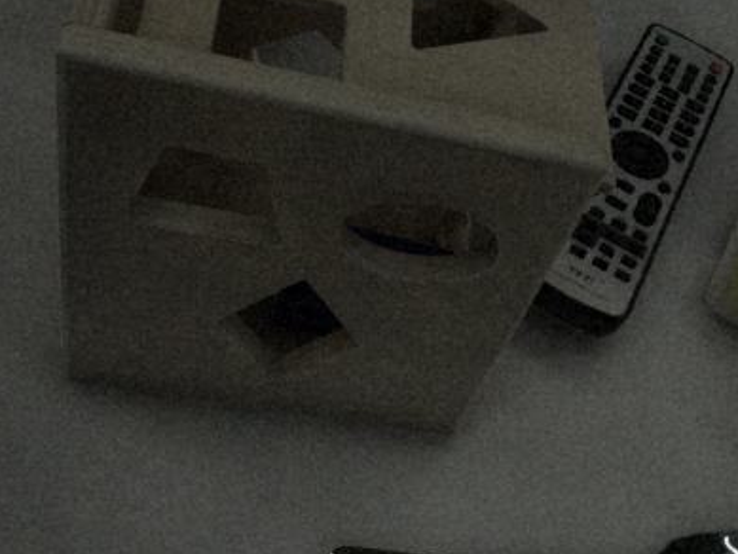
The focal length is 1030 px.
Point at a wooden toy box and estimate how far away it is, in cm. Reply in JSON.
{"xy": [167, 308], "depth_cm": 31.8}
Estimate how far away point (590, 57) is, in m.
0.315
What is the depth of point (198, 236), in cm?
29.1
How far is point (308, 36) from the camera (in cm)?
48.4
